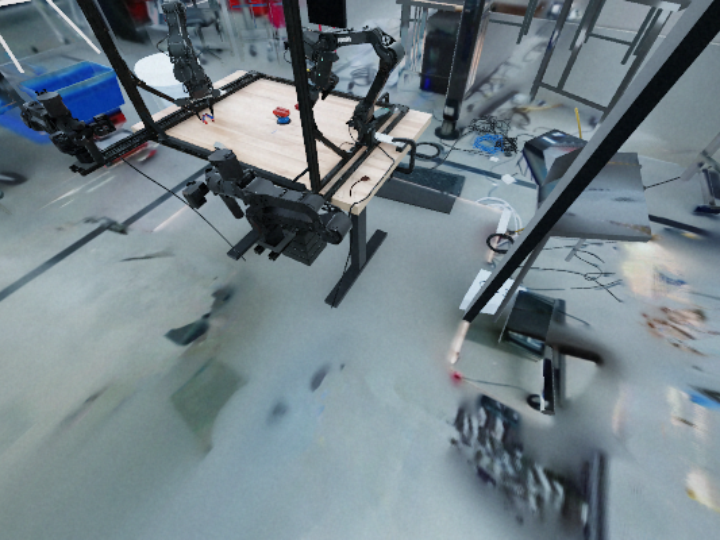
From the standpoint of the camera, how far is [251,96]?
168.8cm

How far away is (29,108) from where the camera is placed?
1.213 metres

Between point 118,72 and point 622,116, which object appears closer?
point 622,116

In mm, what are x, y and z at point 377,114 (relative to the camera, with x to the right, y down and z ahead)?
(83, -733, 1505)

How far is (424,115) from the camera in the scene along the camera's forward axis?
5.086ft

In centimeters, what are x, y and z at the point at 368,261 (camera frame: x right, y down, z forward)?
(5.4, -6.6, 208.2)

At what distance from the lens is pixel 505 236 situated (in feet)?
7.242

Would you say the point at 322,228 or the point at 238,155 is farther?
the point at 238,155

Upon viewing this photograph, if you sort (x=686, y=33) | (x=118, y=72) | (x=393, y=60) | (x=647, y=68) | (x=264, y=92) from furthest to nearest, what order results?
1. (x=264, y=92)
2. (x=118, y=72)
3. (x=393, y=60)
4. (x=647, y=68)
5. (x=686, y=33)

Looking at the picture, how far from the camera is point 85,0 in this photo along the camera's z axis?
1083 millimetres

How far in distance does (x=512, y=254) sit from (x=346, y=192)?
0.735 m

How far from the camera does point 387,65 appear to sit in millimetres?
1076

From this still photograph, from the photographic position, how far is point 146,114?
136.9 centimetres

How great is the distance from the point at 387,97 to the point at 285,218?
1.090 metres

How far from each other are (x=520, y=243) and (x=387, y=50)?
2.811ft

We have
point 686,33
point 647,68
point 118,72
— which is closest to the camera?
point 686,33

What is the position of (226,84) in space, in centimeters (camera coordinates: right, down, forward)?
(-71.0, -99.5, 173.4)

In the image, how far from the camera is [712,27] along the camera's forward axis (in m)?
0.675

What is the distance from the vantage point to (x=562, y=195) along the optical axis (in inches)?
42.06

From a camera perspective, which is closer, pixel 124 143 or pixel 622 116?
pixel 622 116

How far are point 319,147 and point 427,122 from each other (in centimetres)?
54.8

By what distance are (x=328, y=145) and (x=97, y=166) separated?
943mm

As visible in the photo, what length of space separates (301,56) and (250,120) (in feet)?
2.564
